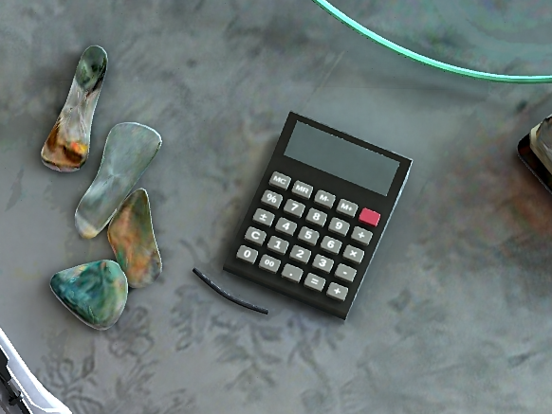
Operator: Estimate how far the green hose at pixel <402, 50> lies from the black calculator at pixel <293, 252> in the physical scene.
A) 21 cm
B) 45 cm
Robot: A)
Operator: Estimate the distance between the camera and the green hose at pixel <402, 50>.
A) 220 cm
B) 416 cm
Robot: A)
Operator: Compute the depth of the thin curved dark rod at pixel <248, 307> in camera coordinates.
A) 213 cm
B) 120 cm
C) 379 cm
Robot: A)
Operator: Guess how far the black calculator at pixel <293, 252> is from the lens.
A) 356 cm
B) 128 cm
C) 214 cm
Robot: C)
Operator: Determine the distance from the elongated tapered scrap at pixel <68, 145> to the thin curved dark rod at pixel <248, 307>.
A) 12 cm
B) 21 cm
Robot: B)
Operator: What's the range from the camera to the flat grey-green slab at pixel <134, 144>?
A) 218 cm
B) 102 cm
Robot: A)
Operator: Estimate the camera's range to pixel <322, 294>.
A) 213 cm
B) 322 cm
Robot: A)
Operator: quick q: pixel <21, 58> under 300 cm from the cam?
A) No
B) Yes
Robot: B)
